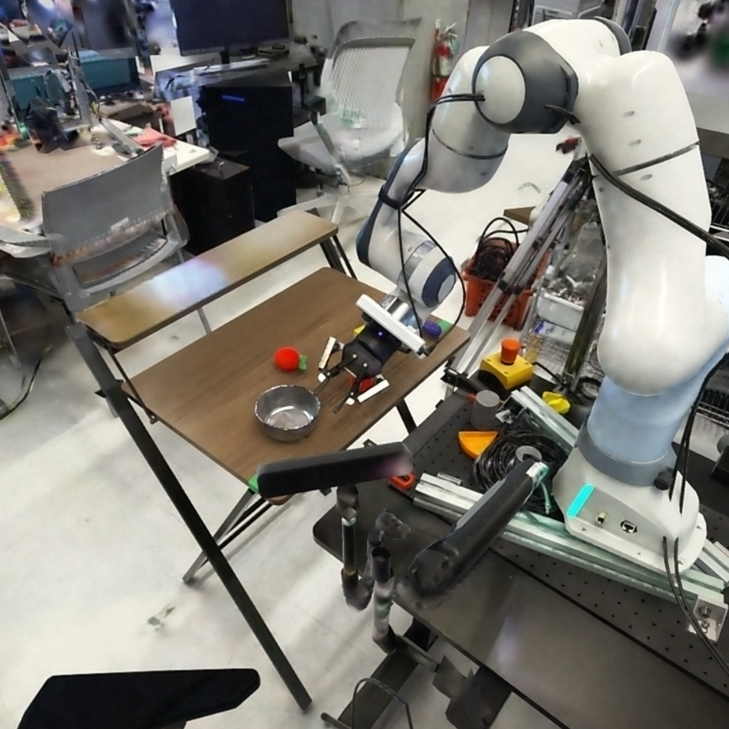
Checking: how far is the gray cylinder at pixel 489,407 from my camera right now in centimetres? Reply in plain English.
The gray cylinder at pixel 489,407 appears at a camera distance of 110 centimeters.

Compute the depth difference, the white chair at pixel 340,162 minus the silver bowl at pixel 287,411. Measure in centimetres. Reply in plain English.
Subtracting the depth of the silver bowl at pixel 287,411 from that of the white chair at pixel 340,162 gives 162 centimeters.

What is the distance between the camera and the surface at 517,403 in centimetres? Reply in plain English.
The camera's distance to the surface at 517,403 comes out to 114 centimeters.

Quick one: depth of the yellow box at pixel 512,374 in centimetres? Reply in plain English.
The estimated depth of the yellow box at pixel 512,374 from the camera is 119 centimeters.

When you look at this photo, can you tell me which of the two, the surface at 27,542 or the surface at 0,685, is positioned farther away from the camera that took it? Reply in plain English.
From the camera's viewpoint, the farther of the surface at 27,542 and the surface at 0,685 is the surface at 27,542.

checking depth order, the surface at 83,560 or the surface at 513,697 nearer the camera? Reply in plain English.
Comparing the surface at 83,560 with the surface at 513,697, the nearer to the camera is the surface at 513,697.

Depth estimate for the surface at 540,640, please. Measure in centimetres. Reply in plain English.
The surface at 540,640 has a depth from the camera of 84 centimeters.

